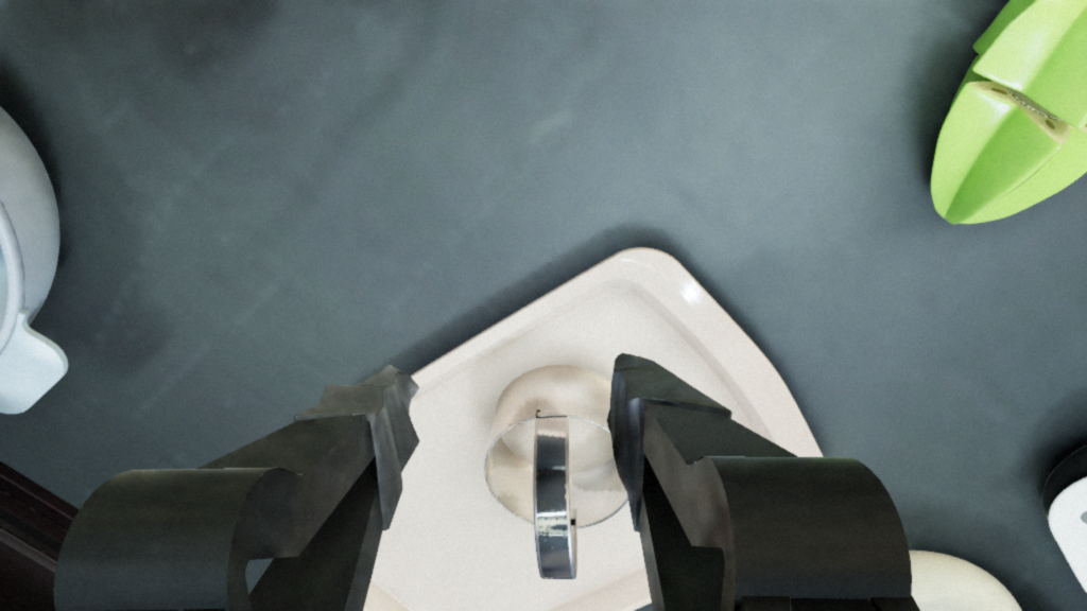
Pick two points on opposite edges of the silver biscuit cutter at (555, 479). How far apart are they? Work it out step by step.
Physical span ~ 8.0 cm
Opposite edges: (539, 368), (570, 579)
Apparent span = sqrt((570 - 539)**2 + (579 - 368)**2) = 213 px
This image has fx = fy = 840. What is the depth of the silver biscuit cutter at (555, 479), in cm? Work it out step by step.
Depth = focal length * physical span / apparent span = 840 * 8.0 / 213 = 31.5 cm
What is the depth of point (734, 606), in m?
0.092
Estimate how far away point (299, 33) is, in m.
0.274
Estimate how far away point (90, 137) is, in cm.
29.6
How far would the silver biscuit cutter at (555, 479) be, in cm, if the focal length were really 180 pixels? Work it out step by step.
Depth = focal length * physical span / apparent span = 180 * 8.0 / 213 = 6.8 cm
